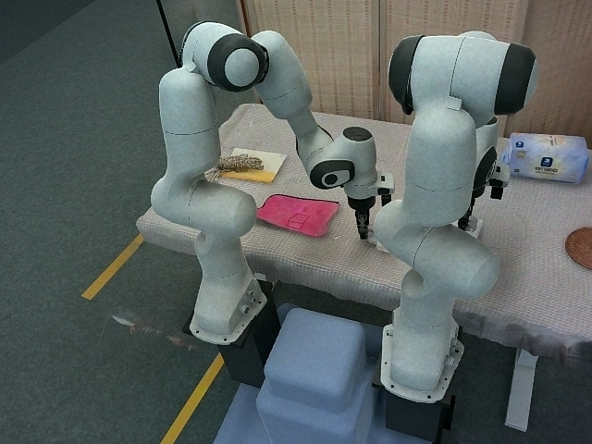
Question: distance camera the pink cloth located at (x=312, y=214)
Answer in a sentence.
Answer: From the viewpoint of this photo, the pink cloth located at (x=312, y=214) is 1521 millimetres away.

Question: distance camera the surface at (x=460, y=223)
Answer in a sentence.
Answer: From the viewpoint of this photo, the surface at (x=460, y=223) is 1286 millimetres away.

Question: distance camera the light blue tissue pack located at (x=539, y=158)
Answer in a sentence.
Answer: From the viewpoint of this photo, the light blue tissue pack located at (x=539, y=158) is 1458 millimetres away.

Question: distance camera the surface at (x=202, y=258)
Answer in a sentence.
Answer: From the viewpoint of this photo, the surface at (x=202, y=258) is 1163 millimetres away.

Question: distance camera the surface at (x=234, y=352)
Answer in a sentence.
Answer: From the viewpoint of this photo, the surface at (x=234, y=352) is 1438 millimetres away.

Question: distance camera the surface at (x=469, y=255)
Answer in a sentence.
Answer: From the viewpoint of this photo, the surface at (x=469, y=255) is 849 millimetres away.

Question: I'm wondering how far the pink cloth located at (x=312, y=214) is from the light blue tissue pack located at (x=539, y=158). Answer in a sentence.
Answer: The vector from the light blue tissue pack located at (x=539, y=158) to the pink cloth located at (x=312, y=214) has a length of 692 millimetres.

Question: Estimate how far from the lens the surface at (x=407, y=275) is. Answer in a sentence.
Answer: The depth of the surface at (x=407, y=275) is 1031 millimetres.

